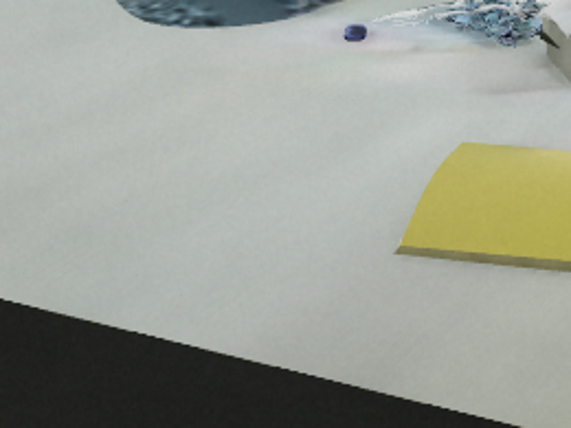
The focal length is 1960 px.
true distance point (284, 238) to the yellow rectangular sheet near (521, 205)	0.8 feet
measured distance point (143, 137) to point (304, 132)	0.6 feet
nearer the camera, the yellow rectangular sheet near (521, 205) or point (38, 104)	The yellow rectangular sheet near (521, 205)
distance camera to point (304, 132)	7.2 feet
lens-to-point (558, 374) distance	5.4 feet
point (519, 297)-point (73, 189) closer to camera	Point (519, 297)
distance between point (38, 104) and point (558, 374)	2.9 feet
